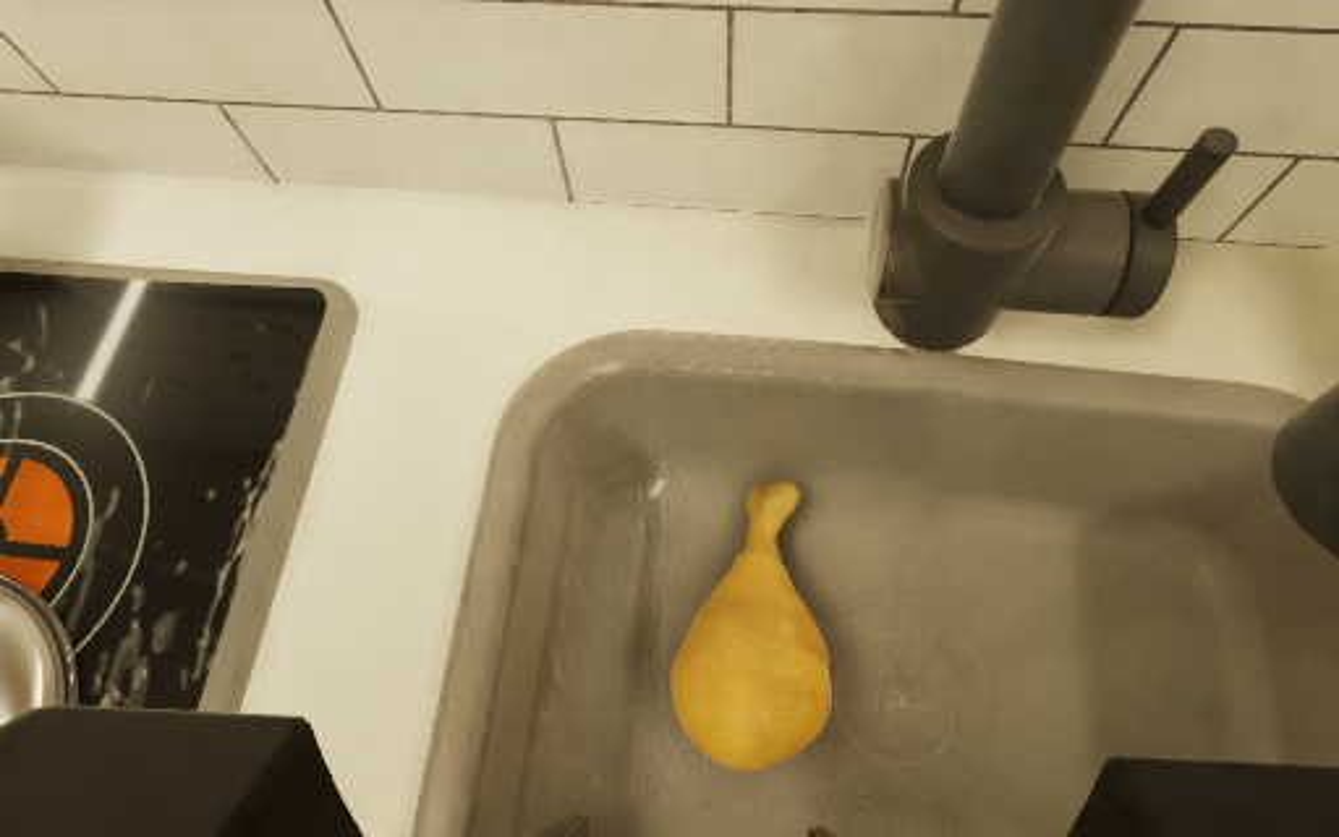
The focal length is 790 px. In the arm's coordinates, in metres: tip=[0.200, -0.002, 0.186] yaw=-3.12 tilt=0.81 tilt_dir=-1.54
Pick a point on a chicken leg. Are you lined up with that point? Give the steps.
Chicken leg: at (746, 717)
Going straight down, the gripper lands at: (700, 809)
Offset right in the image: about 0.013 m
Offset up in the image: about 0.025 m
Image right, in the arm's axes = (cos(yaw), sin(yaw)) = (cos(-3.12), sin(-3.12)) = (-1.000, -0.022)
Image up, in the arm's axes = (-sin(yaw), cos(yaw)) = (0.022, -1.000)
Move = offset right * image right + offset up * image up = 0.013 * (-1.000, -0.022) + 0.025 * (0.022, -1.000) = (-0.012, -0.025) m
Goal = tip + move = (0.200, -0.002) + (-0.012, -0.025) = (0.188, -0.027) m
Length of the move = sqrt((-0.012)^2 + (-0.025)^2) = 0.028 m
Lined up (within 0.02 m)? 0.028 >= 0.02, so no
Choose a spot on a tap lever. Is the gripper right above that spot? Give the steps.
Tap lever: at (1199, 160)
Going straight down, the gripper lands at: (700, 809)
Offset right in the image: about 0.104 m
Offset up in the image: about 0.135 m
Image right, in the arm's axes = (cos(yaw), sin(yaw)) = (cos(-3.12), sin(-3.12)) = (-1.000, -0.022)
Image up, in the arm's axes = (-sin(yaw), cos(yaw)) = (0.022, -1.000)
Move = offset right * image right + offset up * image up = 0.104 * (-1.000, -0.022) + 0.135 * (0.022, -1.000) = (-0.101, -0.137) m
Goal = tip + move = (0.200, -0.002) + (-0.101, -0.137) = (0.099, -0.139) m
Length of the move = sqrt((-0.101)^2 + (-0.137)^2) = 0.170 m
Lined up (within 0.02 m)? 0.170 >= 0.02, so no
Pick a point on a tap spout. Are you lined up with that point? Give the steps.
Tap spout: at (1031, 113)
Going straight down, the gripper lands at: (700, 809)
Offset right in the image: about 0.061 m
Offset up in the image: about 0.129 m
Image right, in the arm's axes = (cos(yaw), sin(yaw)) = (cos(-3.12), sin(-3.12)) = (-1.000, -0.022)
Image up, in the arm's axes = (-sin(yaw), cos(yaw)) = (0.022, -1.000)
Move = offset right * image right + offset up * image up = 0.061 * (-1.000, -0.022) + 0.129 * (0.022, -1.000) = (-0.058, -0.130) m
Goal = tip + move = (0.200, -0.002) + (-0.058, -0.130) = (0.142, -0.132) m
Length of the move = sqrt((-0.058)^2 + (-0.130)^2) = 0.142 m
Lined up (within 0.02 m)? 0.142 >= 0.02, so no
